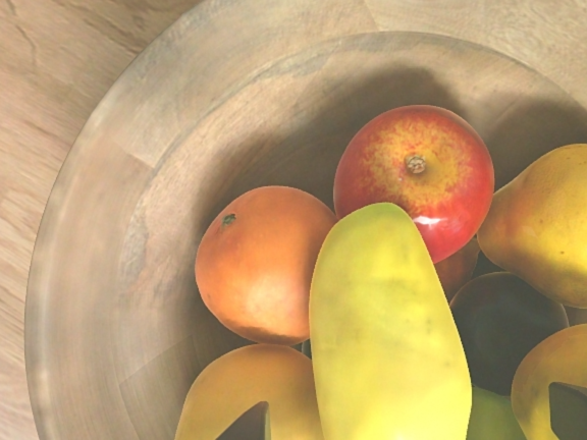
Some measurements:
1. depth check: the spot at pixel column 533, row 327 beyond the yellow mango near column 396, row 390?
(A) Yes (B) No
A
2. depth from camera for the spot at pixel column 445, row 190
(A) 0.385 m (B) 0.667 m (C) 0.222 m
C
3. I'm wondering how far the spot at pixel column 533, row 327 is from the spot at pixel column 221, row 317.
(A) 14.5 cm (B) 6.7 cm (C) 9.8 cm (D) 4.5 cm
A
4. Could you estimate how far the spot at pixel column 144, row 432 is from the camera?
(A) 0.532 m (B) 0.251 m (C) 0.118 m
B
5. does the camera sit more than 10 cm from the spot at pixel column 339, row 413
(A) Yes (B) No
A
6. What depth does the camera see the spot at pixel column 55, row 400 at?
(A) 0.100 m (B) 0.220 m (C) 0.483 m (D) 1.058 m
B
